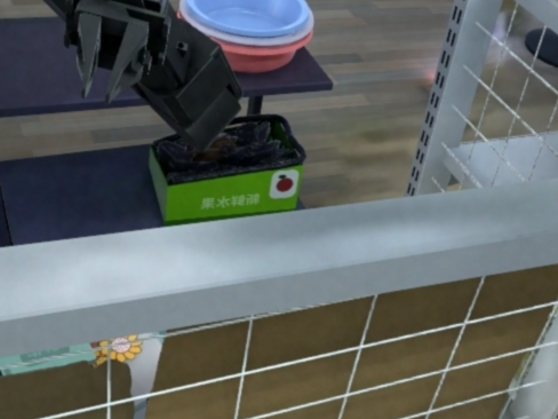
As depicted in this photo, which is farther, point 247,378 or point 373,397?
point 373,397

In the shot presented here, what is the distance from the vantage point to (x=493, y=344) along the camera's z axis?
82.7 centimetres

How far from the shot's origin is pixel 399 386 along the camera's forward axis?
80.3cm

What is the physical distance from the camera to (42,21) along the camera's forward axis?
90.81 inches

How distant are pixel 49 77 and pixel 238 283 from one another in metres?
1.668

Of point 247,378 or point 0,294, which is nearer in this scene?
point 0,294

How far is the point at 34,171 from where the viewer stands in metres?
2.508

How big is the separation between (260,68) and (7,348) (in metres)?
1.765

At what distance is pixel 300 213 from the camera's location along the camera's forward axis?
611 mm

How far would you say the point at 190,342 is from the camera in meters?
0.650

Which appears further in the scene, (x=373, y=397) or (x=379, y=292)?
(x=373, y=397)

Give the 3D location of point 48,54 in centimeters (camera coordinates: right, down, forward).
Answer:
(-61.6, -41.4, 215.4)

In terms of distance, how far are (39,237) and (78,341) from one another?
1841 mm

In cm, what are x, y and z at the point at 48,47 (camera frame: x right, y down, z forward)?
(-62.4, -43.8, 218.2)

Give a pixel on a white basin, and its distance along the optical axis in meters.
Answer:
(188, 15), 2.153 meters

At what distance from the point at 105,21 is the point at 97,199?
5.608 feet

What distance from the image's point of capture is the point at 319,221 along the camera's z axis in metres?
0.607

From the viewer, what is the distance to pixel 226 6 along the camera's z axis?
2.363 m
